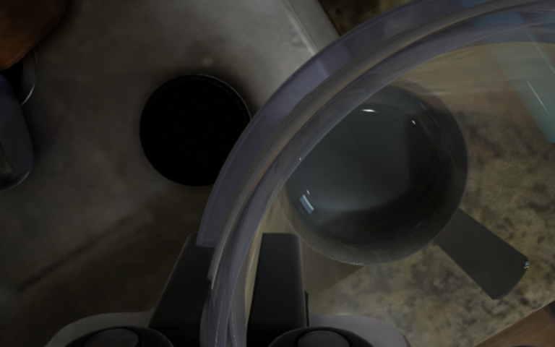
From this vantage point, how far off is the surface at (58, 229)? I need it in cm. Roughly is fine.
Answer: roughly 47 cm
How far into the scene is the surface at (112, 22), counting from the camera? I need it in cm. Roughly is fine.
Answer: roughly 43 cm
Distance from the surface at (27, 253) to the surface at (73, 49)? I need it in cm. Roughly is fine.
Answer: roughly 19 cm
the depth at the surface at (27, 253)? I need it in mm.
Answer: roughly 469 mm
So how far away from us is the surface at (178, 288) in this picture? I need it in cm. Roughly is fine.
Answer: roughly 7 cm
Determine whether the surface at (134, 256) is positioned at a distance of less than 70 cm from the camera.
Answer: yes
